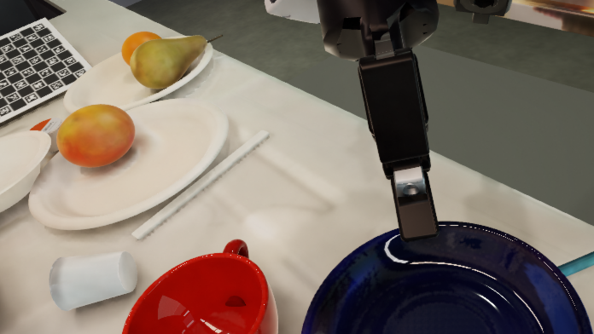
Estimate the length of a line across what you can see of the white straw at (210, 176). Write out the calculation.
Real size ≈ 17.4 cm
Opposite edges: (134, 237), (267, 131)
Apparent size = √((267 − 134)² + (237 − 131)²) = 170 px
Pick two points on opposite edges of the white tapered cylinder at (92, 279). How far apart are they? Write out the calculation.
Real size ≈ 3.8 cm
Opposite edges: (90, 254), (95, 302)
Apparent size = √((95 − 90)² + (302 − 254)²) = 48 px
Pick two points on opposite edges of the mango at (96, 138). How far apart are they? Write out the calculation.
Real size ≈ 6.9 cm
Opposite edges: (86, 106), (105, 165)
Apparent size = √((105 − 86)² + (165 − 106)²) = 62 px
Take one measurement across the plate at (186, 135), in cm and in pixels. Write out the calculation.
Real size ≈ 21.9 cm
Opposite edges: (37, 220), (221, 109)
Apparent size = √((221 − 37)² + (220 − 109)²) = 215 px
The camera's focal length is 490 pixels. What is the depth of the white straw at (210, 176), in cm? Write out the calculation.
Depth = focal length × real size ÷ apparent size = 490 × 17.4 ÷ 170 = 50.2 cm
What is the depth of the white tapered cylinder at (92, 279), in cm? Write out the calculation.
Depth = focal length × real size ÷ apparent size = 490 × 3.8 ÷ 48 = 38.8 cm
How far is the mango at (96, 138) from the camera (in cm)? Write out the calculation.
Depth = focal length × real size ÷ apparent size = 490 × 6.9 ÷ 62 = 54.5 cm
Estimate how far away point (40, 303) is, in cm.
42.4
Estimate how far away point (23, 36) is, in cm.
83.9
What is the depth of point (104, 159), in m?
0.55
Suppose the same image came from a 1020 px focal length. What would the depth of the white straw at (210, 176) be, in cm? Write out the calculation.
Depth = focal length × real size ÷ apparent size = 1020 × 17.4 ÷ 170 = 104.4 cm
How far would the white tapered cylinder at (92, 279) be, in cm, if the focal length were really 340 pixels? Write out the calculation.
Depth = focal length × real size ÷ apparent size = 340 × 3.8 ÷ 48 = 26.9 cm
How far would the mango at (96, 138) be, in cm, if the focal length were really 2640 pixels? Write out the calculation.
Depth = focal length × real size ÷ apparent size = 2640 × 6.9 ÷ 62 = 293.8 cm
